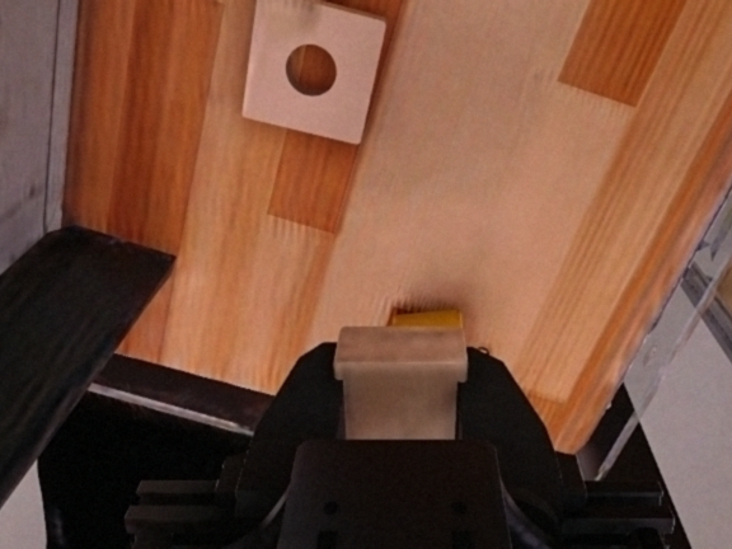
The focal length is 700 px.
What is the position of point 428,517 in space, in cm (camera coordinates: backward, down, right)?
(-8.7, 3.0, 0.8)

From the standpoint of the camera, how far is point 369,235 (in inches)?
11.19

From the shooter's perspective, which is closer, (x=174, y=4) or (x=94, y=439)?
(x=174, y=4)

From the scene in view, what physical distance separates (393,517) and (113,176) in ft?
0.753

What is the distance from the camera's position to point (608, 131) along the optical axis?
10.09 inches

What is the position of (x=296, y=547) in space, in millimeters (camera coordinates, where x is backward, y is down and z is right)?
(-84, 32, -8)

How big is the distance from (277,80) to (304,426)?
5.81 inches

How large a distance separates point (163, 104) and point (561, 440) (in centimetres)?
22.9

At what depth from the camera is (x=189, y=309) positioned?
307mm

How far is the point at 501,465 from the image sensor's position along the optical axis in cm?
12.6

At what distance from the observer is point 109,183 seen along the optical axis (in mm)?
282

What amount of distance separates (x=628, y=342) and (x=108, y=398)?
37.9 cm

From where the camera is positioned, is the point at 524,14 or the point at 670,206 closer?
the point at 524,14

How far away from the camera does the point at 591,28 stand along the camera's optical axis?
24.0cm

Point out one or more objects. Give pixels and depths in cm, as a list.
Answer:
- wooden block [289, 108]: 25.2 cm

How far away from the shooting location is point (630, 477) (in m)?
0.567

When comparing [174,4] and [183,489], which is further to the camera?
[174,4]

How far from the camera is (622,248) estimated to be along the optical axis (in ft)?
0.912
